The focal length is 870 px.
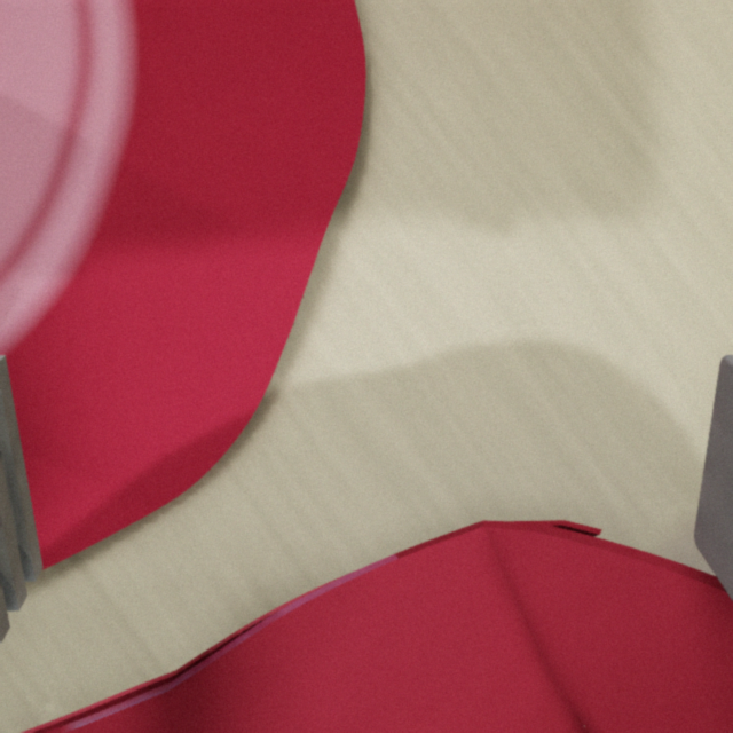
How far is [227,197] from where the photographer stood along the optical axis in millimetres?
130

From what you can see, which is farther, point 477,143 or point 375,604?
point 477,143

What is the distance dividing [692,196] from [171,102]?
0.265 feet

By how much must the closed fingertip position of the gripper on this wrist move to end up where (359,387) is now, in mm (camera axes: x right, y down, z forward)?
(-1, -4, 66)

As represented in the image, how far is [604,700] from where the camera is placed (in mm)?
104

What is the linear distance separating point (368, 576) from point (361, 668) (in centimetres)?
1.0

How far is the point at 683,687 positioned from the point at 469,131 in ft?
0.281

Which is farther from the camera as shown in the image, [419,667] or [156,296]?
[156,296]

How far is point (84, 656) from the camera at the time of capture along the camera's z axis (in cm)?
14.2

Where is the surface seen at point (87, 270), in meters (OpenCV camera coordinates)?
(-0.041, -0.014, 0.127)

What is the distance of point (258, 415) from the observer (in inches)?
5.52

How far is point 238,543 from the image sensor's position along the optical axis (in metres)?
0.141

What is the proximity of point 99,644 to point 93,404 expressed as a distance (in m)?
0.041

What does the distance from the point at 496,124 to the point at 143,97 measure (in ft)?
0.177

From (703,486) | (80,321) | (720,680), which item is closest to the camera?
(703,486)

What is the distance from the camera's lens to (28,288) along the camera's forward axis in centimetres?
12.7

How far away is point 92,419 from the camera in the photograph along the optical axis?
0.438 ft

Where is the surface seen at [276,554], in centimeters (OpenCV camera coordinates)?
(-1.5, 3.0, 14.1)

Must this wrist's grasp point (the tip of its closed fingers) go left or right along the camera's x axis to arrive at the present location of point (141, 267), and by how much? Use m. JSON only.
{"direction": "left", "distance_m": 0.033}

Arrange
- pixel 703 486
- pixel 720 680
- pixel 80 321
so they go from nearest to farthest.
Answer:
pixel 703 486
pixel 720 680
pixel 80 321

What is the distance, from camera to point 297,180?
5.23 inches

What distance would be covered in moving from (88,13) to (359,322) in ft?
0.194

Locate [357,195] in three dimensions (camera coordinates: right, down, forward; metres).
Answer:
(-0.001, -0.027, 0.139)

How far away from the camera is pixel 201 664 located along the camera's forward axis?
3.94 inches

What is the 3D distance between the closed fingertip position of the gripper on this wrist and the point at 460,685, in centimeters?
4.0

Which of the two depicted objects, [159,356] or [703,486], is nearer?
[703,486]

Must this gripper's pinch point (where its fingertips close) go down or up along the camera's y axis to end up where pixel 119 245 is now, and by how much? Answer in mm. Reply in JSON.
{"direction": "up", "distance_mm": 25}
